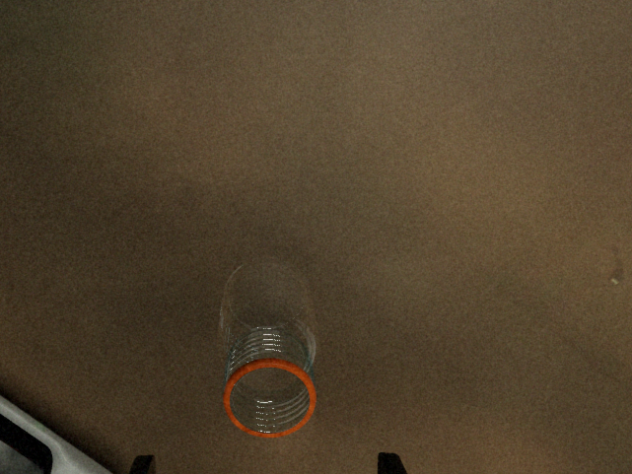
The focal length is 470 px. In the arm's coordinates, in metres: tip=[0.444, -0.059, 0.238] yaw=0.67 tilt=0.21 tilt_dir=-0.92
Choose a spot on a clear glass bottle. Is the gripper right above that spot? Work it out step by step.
Clear glass bottle: at (278, 353)
Where the gripper would land: (263, 278)
Error right in the image: about 0.006 m
Error up in the image: about 0.008 m, ignoring height (the point only appears below the landing spot because of the viewpoint)
Image right, in the arm's axes = (cos(yaw), sin(yaw)) = (cos(0.67), sin(0.67)) = (0.784, 0.621)
Image up, in the arm's axes = (-sin(yaw), cos(yaw)) = (-0.621, 0.784)
Move = error right * image right + error up * image up = 0.006 * (0.784, 0.621) + 0.008 * (-0.621, 0.784) = (0.000, 0.010) m
Goal = tip + move = (0.444, -0.059) + (0.000, 0.010) = (0.444, -0.049) m
Distance to move = sqrt(0.000^2 + 0.010^2) = 0.010 m
Lined up (within 0.02 m)? 0.010 < 0.02, so yes
